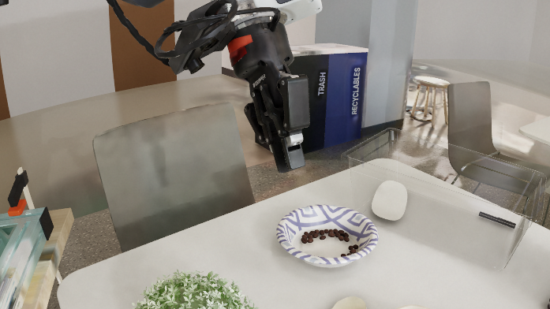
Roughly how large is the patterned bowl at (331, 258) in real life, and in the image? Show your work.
True span ≈ 14.7 cm
Edge pixels: (276, 230), (377, 241)
Apparent span = sqrt((377 - 276)^2 + (241 - 230)^2) = 102 px
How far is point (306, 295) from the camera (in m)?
0.470
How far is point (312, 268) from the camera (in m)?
0.520
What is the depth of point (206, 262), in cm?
51.6
